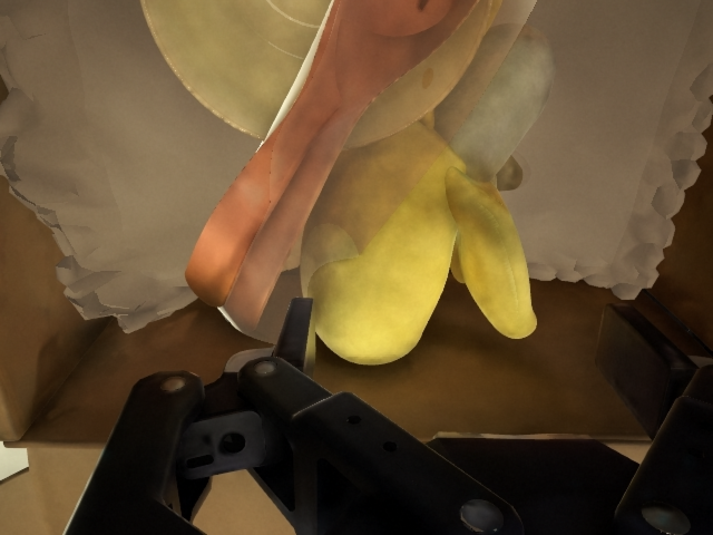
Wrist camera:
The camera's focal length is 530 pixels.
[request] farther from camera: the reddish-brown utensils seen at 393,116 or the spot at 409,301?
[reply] the spot at 409,301
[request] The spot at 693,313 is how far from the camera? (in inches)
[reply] approx. 7.7 in
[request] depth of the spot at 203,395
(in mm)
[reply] approx. 111 mm
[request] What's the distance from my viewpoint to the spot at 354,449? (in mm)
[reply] approx. 85 mm
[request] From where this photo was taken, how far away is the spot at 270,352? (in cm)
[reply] approx. 13.1 cm
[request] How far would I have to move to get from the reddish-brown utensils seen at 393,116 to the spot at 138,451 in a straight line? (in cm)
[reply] approx. 8.9 cm
